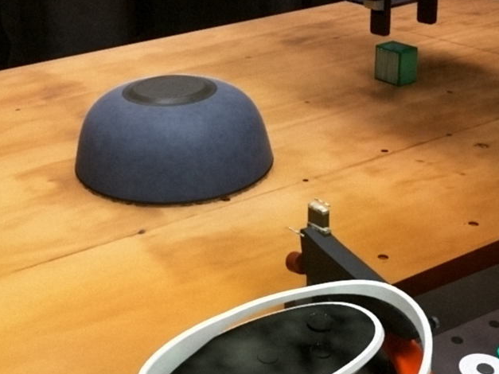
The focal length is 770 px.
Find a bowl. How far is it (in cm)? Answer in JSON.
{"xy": [211, 130], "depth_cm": 58.6}
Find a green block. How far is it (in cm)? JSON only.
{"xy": [399, 70], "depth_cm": 79.2}
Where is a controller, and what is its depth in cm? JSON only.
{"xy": [247, 370], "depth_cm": 31.9}
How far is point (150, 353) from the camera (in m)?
0.423
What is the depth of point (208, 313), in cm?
45.5
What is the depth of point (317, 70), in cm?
86.9
